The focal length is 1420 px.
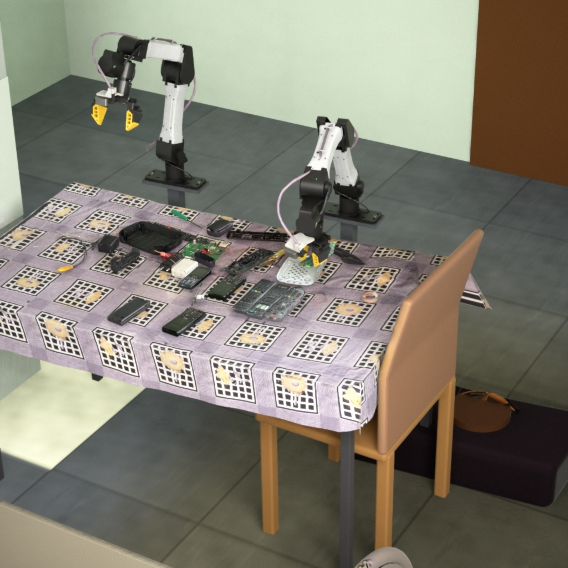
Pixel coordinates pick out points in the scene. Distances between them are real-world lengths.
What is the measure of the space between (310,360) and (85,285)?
0.777 metres

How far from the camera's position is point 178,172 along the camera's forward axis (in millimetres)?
4651

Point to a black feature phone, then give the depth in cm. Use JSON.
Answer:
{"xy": [223, 290], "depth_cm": 406.9}

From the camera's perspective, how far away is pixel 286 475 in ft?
14.793

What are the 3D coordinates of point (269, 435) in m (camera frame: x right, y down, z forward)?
(-0.041, 0.433, 4.065)

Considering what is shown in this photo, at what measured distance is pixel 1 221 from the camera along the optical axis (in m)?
4.641

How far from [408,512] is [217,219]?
1088 mm

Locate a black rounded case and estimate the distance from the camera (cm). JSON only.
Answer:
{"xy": [218, 227], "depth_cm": 438.9}

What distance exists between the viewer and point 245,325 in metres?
3.929

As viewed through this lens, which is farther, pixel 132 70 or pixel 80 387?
pixel 80 387

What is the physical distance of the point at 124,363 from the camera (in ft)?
12.890

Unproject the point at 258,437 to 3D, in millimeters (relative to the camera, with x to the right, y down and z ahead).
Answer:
(-83, 507, 4686)

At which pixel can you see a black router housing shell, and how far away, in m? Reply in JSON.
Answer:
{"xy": [145, 242], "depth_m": 4.357}

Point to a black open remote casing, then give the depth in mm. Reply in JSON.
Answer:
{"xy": [242, 265], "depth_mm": 4200}

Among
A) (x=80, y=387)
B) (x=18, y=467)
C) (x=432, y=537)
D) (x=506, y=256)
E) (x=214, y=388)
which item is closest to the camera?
(x=214, y=388)

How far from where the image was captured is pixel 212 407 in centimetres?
483.6

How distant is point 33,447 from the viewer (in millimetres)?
4653

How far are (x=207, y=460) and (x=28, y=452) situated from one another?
1.944ft

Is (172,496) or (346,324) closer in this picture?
(346,324)

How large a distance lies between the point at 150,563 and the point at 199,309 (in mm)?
790

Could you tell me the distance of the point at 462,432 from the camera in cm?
442.5
